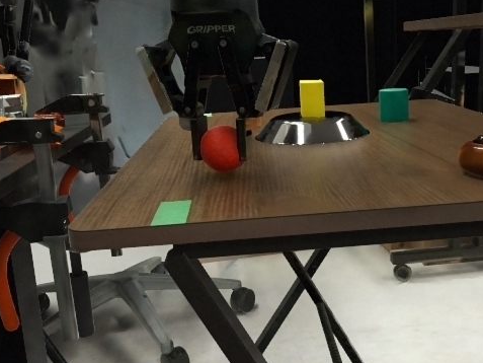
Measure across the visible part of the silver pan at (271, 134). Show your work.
Actual size ≈ 11.7 cm
Opposite edges: (262, 129), (362, 126)
Apparent size = √((362 - 262)² + (129 - 126)²) = 100 px
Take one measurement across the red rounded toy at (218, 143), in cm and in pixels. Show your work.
Actual size ≈ 4.2 cm
Opposite edges: (213, 126), (226, 172)
Apparent size = √((226 - 213)² + (172 - 126)²) = 48 px
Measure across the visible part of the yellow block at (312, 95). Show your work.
Actual size ≈ 4.3 cm
Opposite edges: (312, 80), (312, 117)
Apparent size = 117 - 80 = 37 px
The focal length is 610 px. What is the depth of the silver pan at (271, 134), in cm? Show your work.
Distance from the camera = focal length × actual size / apparent size = 610 × 11.7 / 100 = 71.4 cm
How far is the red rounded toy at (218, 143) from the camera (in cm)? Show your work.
Distance from the camera = focal length × actual size / apparent size = 610 × 4.2 / 48 = 53.4 cm
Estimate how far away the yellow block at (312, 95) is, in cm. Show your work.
Distance from the camera = focal length × actual size / apparent size = 610 × 4.3 / 37 = 70.9 cm
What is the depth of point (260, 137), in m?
0.714
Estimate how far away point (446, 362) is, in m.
1.532
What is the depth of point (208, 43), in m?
0.511
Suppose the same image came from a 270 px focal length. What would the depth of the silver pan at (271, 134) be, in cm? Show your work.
Distance from the camera = focal length × actual size / apparent size = 270 × 11.7 / 100 = 31.6 cm
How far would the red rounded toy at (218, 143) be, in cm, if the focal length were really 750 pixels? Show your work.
Distance from the camera = focal length × actual size / apparent size = 750 × 4.2 / 48 = 65.6 cm
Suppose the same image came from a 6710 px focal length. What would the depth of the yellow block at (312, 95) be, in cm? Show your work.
Distance from the camera = focal length × actual size / apparent size = 6710 × 4.3 / 37 = 779.8 cm
